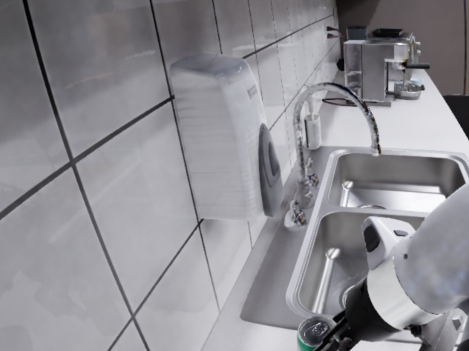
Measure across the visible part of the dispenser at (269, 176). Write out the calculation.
True span ≈ 14.2 cm
Edges: (262, 123), (275, 214)
Span in the image = √((275 - 262)² + (214 - 123)²) = 92 px
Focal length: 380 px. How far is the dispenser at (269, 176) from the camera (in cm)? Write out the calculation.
Depth = focal length · true span / span in the image = 380 · 14.2 / 92 = 58.7 cm
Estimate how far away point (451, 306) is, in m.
0.306
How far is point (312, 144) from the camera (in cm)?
125.3
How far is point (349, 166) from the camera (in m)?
1.245
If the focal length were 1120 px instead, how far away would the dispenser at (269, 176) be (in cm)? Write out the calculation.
Depth = focal length · true span / span in the image = 1120 · 14.2 / 92 = 172.9 cm
